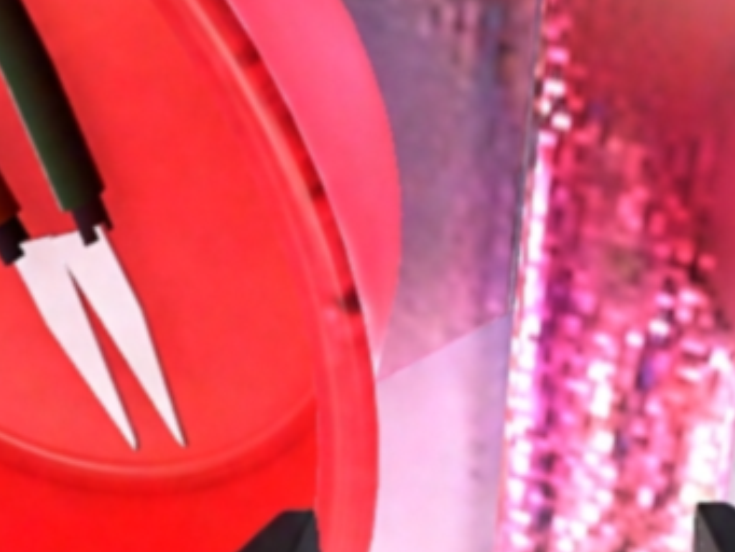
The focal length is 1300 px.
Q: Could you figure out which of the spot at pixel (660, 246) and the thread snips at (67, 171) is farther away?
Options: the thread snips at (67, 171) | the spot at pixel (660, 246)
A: the thread snips at (67, 171)
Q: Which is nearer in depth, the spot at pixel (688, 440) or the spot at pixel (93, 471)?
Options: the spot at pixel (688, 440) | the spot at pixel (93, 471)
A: the spot at pixel (688, 440)
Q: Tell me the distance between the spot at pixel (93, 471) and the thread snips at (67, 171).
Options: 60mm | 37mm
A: 60mm
